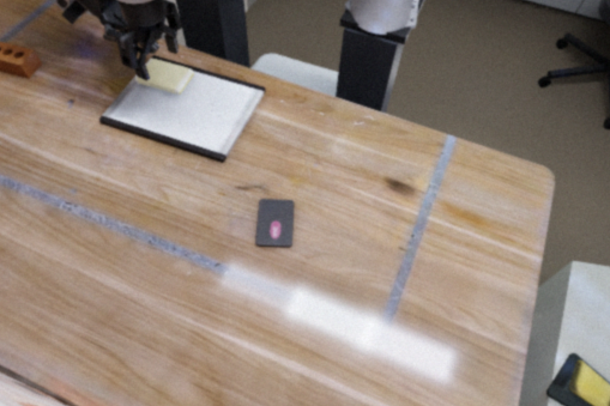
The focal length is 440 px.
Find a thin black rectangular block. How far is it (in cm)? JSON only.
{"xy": [267, 226], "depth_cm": 79.4}
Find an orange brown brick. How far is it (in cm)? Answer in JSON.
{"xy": [16, 60], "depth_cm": 95.2}
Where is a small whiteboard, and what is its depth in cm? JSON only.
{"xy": [201, 127], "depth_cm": 90.6}
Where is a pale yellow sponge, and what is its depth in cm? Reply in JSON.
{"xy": [171, 80], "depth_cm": 94.9}
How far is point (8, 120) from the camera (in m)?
0.912
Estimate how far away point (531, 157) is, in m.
2.040
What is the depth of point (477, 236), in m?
0.808
